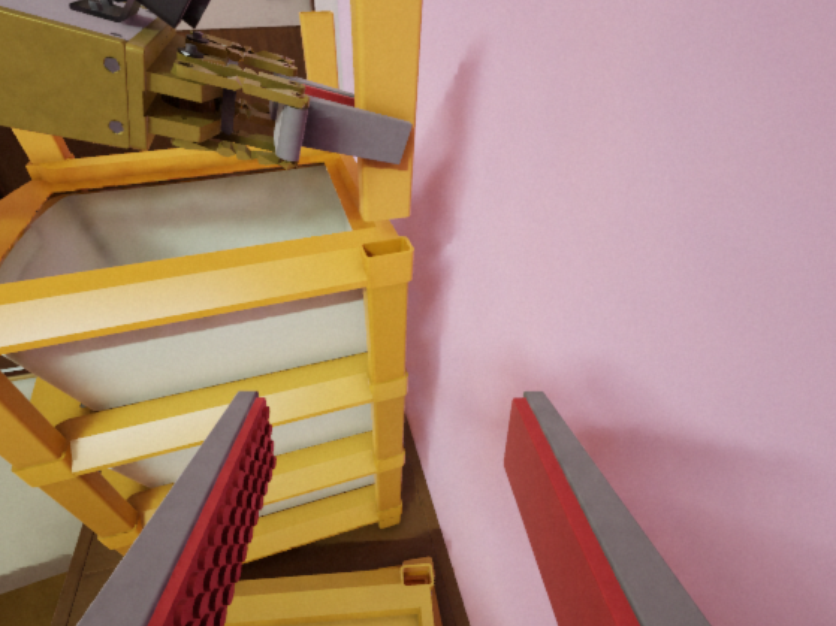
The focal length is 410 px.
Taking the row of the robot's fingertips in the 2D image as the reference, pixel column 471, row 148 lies above it.
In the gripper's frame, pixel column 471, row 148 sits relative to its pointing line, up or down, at 5 centimetres up.
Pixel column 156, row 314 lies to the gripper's left.
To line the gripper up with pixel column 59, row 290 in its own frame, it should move 21 centimetres to the left and 3 centimetres down.
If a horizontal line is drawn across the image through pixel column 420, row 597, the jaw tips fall above it.
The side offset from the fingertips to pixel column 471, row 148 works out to 6 centimetres to the right.
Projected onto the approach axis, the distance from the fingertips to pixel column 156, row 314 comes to 16 centimetres.
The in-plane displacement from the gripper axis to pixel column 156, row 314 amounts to 15 centimetres to the left and 4 centimetres down.
